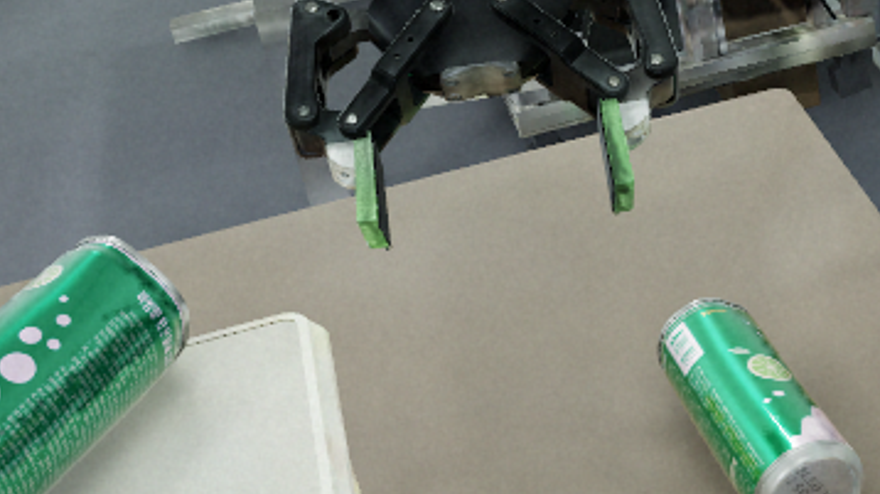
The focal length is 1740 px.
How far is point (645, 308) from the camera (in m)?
0.948
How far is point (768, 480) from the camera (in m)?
0.746
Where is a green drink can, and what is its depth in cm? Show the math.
Position in the image: (780, 433)
Edge pixels: (713, 454), (803, 386)
Size in the image = sqrt((803 - 713)^2 + (454 - 386)^2) = 113 px
True size: about 5.1 cm
Depth = focal length * true size / size in the image = 1740 * 5.1 / 113 = 78.5 cm
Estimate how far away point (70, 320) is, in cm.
54.3
